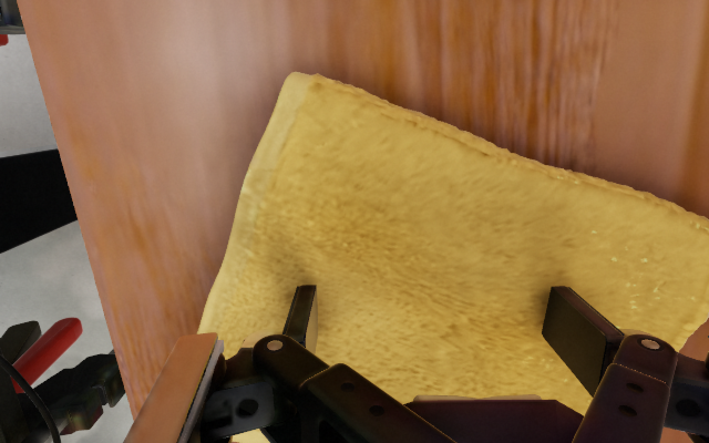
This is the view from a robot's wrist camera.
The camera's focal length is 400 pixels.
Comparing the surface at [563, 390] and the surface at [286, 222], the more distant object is the surface at [563, 390].
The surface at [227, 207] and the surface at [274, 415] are 0.085 meters apart.
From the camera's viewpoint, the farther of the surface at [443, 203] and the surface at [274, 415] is the surface at [443, 203].
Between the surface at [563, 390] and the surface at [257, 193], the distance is 0.144 meters.
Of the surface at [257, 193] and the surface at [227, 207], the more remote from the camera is the surface at [227, 207].
